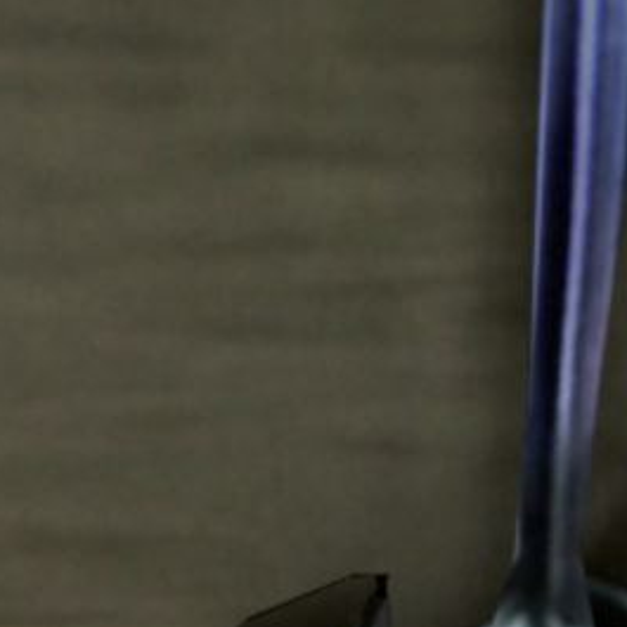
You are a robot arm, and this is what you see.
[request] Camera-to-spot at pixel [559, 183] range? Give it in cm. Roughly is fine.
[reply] 11
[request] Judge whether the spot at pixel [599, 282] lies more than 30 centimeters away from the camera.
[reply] no
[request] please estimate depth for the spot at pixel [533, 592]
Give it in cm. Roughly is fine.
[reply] 12
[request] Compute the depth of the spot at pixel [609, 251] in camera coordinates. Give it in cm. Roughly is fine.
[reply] 11
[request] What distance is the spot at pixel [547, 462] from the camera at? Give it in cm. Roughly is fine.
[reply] 11
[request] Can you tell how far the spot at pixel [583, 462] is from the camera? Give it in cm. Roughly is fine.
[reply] 11
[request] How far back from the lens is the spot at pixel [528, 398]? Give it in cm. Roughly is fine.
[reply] 11
